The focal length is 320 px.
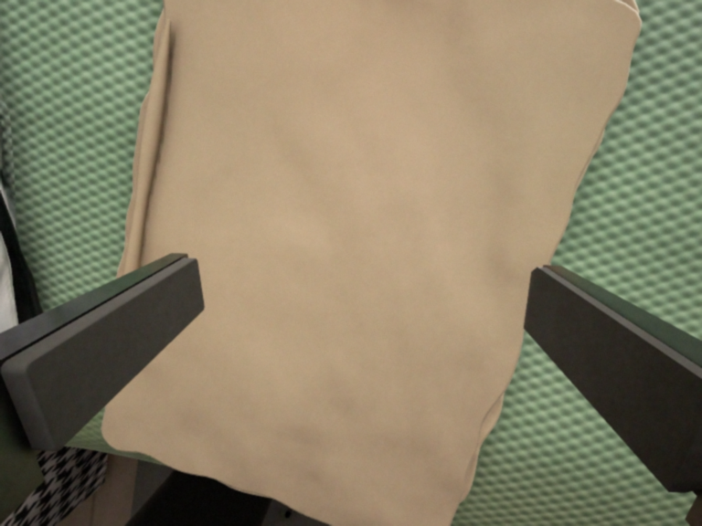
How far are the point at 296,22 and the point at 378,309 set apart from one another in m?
0.14

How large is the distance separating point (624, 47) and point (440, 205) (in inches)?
3.76

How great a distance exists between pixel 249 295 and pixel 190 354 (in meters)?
0.05

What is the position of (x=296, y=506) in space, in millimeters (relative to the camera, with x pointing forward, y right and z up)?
(178, -30, -136)

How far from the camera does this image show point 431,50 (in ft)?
0.46

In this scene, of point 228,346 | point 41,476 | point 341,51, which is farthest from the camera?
point 228,346

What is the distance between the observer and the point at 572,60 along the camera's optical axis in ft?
0.44

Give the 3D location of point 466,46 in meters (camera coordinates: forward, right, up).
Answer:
(0.138, 0.050, 0.094)

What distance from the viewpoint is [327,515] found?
17.6 centimetres

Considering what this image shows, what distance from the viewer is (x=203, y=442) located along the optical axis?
18.2cm

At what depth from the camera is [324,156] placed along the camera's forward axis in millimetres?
151

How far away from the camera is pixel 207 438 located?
0.18 m

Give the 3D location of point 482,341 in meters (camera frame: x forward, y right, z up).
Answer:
(0.153, 0.063, -0.038)

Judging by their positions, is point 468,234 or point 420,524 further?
point 420,524

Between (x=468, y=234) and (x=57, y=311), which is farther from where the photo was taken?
(x=468, y=234)

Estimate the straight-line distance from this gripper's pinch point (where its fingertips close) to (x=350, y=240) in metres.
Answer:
0.08

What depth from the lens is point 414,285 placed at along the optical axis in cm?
15.3

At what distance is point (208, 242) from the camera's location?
0.17 meters

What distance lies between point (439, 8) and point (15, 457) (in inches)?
7.29

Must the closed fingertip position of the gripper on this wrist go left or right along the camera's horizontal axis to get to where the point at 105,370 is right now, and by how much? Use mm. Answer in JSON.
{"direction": "left", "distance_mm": 42}

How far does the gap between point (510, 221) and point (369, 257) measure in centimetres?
6.6

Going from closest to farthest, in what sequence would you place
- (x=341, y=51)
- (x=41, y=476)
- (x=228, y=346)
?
(x=41, y=476), (x=341, y=51), (x=228, y=346)

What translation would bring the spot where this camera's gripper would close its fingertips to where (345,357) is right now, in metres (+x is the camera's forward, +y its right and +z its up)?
(0.084, -0.005, -0.042)

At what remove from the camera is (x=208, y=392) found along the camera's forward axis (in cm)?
17.5

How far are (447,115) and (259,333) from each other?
0.462ft

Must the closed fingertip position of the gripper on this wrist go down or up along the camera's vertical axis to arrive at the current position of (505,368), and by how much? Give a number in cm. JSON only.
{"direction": "down", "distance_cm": 4.4}

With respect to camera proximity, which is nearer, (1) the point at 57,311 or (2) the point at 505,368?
(1) the point at 57,311
